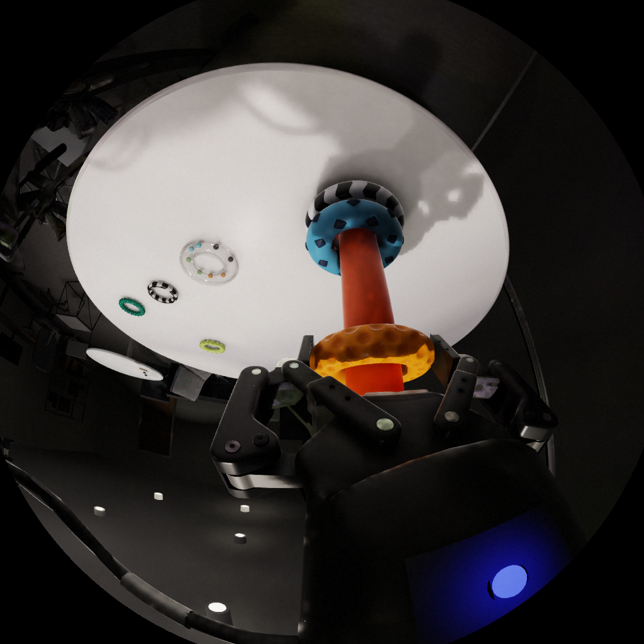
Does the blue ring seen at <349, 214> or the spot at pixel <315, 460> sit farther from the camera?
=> the blue ring seen at <349, 214>
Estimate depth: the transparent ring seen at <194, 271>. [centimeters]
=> approx. 28.6 cm
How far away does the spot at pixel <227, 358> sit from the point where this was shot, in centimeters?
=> approx. 64.7 cm
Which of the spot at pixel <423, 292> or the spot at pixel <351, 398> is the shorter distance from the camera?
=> the spot at pixel <351, 398>
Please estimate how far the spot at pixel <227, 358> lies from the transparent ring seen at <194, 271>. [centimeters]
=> approx. 41.3 cm
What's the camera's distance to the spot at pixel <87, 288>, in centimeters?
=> approx. 32.2 cm
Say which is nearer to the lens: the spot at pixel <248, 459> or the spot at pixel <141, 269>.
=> the spot at pixel <248, 459>
